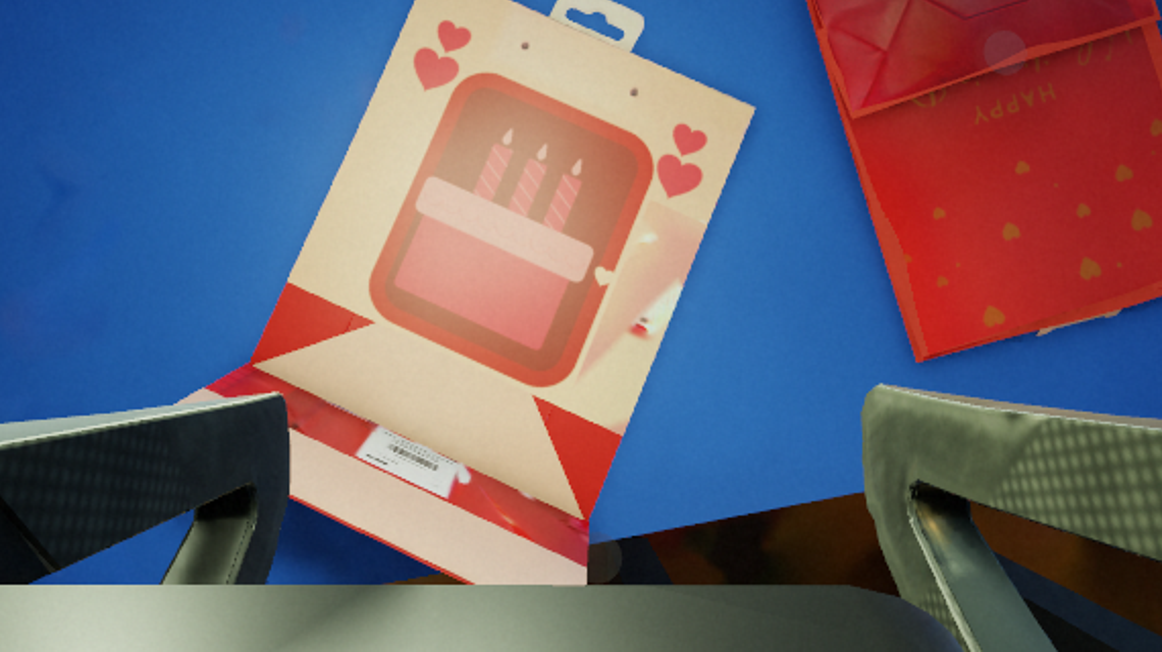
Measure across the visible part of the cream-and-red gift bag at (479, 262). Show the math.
True span ≈ 19.2 cm
Opposite edges: (330, 188), (656, 351)
Span in pixels = √((656 - 330)² + (351 - 188)²) = 364 px
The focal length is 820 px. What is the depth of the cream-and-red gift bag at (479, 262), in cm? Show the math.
Distance from the camera = focal length · true span / span in pixels = 820 · 19.2 / 364 = 43.3 cm
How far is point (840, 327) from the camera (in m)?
0.433
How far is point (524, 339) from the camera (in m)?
0.429
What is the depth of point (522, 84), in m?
0.438
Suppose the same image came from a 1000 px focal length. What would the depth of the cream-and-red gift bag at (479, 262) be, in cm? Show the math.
Distance from the camera = focal length · true span / span in pixels = 1000 · 19.2 / 364 = 52.7 cm
